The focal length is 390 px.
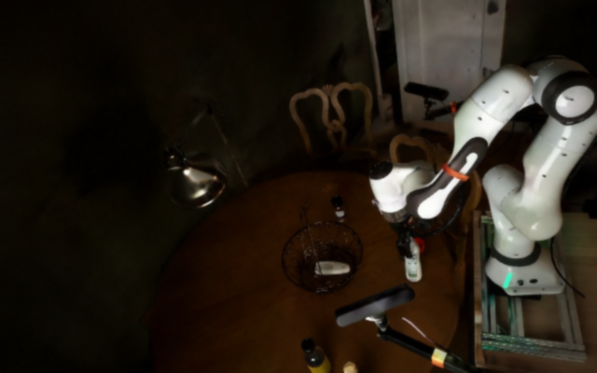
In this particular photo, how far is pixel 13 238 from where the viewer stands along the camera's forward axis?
1.275 m

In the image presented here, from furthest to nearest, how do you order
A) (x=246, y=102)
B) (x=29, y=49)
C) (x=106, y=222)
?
(x=246, y=102) → (x=106, y=222) → (x=29, y=49)

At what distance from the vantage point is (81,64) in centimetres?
134.2

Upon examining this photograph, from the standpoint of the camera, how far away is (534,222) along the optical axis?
97.8 centimetres

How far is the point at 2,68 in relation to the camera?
1.160m

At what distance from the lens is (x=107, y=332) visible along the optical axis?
163.9 centimetres

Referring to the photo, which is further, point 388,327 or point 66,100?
point 66,100

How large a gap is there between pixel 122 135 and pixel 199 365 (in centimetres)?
89.6

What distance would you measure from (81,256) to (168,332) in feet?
1.420

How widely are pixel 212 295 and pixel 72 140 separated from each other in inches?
30.24

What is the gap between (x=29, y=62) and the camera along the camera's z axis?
121.4 centimetres

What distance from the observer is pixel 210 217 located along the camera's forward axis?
1909 mm

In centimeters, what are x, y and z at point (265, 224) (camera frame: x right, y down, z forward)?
(-15.0, 17.1, 178.1)

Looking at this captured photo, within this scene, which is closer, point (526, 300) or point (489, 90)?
point (489, 90)

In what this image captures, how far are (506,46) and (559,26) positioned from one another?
0.300 metres

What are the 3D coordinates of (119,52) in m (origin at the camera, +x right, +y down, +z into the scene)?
(-0.656, -0.491, 1.444)

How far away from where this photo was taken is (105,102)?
1438mm
